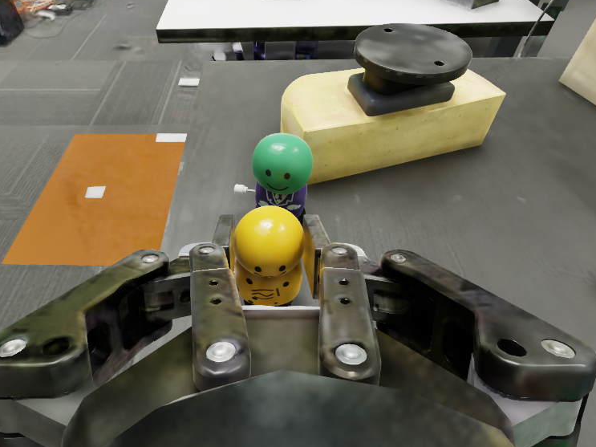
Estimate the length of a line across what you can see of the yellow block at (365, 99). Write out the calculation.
True size ≈ 14.8 cm
Opposite edges: (280, 119), (477, 73)
Size in pixels = √((477 − 280)² + (119 − 73)²) = 202 px
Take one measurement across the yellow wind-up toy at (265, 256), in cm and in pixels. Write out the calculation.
True size ≈ 2.7 cm
Opposite edges: (236, 256), (301, 256)
Size in pixels = 301 − 236 = 65 px
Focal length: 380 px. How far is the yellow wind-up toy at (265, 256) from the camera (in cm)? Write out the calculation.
Depth = focal length × true size ÷ size in pixels = 380 × 2.7 ÷ 65 = 15.8 cm
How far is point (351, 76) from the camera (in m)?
0.26
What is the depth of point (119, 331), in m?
0.11
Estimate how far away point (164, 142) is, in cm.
149.5
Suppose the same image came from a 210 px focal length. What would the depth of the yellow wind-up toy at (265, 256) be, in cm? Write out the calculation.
Depth = focal length × true size ÷ size in pixels = 210 × 2.7 ÷ 65 = 8.7 cm
